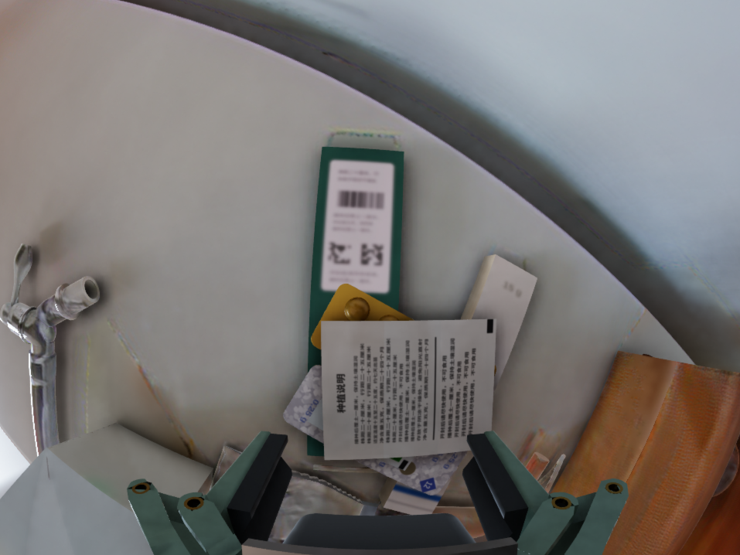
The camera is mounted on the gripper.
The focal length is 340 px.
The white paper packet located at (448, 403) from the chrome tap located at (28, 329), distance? 11.5 inches
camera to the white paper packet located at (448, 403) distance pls 6.9 inches
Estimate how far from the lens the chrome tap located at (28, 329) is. 6.0 inches
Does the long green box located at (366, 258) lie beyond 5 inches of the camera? yes
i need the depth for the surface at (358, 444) 6.7 inches
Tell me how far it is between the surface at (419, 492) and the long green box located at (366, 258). 5.8 inches
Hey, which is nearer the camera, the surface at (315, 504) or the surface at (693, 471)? the surface at (693, 471)
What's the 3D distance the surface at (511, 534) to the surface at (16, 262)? 13.6 inches
